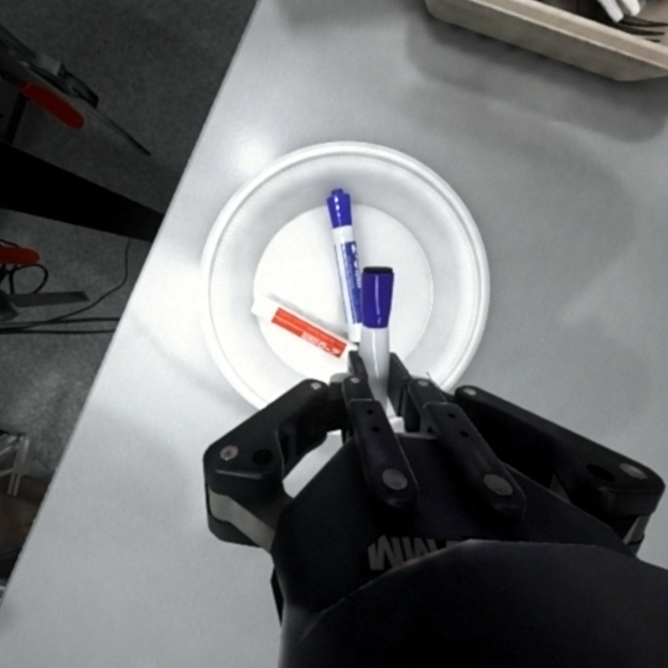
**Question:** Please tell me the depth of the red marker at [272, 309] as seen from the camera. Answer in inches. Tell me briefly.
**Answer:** The red marker at [272, 309] has a depth from the camera of 8.3 in.

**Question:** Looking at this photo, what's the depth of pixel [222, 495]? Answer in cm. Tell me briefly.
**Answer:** Pixel [222, 495] lies at roughly 7.9 cm from the camera.

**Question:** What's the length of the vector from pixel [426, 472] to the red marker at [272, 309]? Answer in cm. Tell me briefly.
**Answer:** distance from pixel [426, 472] to the red marker at [272, 309] is roughly 16.1 cm

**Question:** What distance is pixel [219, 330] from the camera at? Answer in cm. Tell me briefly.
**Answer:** The depth of pixel [219, 330] is 20.3 cm.

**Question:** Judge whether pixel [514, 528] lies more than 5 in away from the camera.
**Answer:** no

